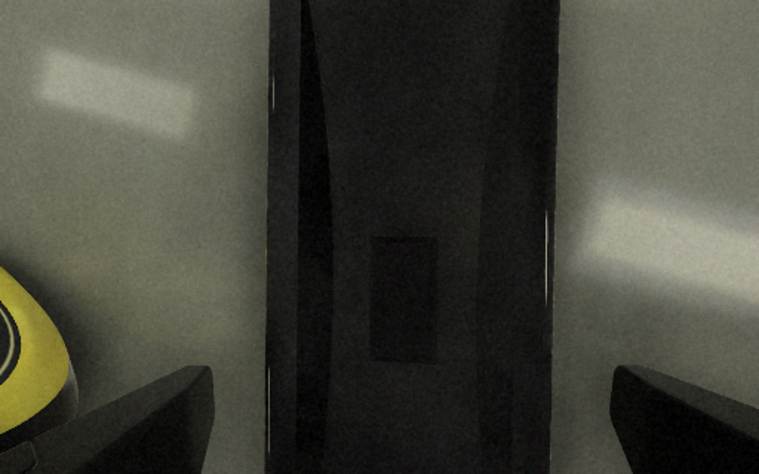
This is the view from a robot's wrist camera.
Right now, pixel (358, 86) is 5cm from the gripper tips.
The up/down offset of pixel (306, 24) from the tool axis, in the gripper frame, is 6cm up.
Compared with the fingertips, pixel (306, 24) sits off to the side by 2cm left.
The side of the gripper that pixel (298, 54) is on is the left.
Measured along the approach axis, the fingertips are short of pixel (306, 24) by 1cm.
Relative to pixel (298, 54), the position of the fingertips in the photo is lower.
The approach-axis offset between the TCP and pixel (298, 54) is 1cm.
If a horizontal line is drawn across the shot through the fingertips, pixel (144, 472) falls below it.
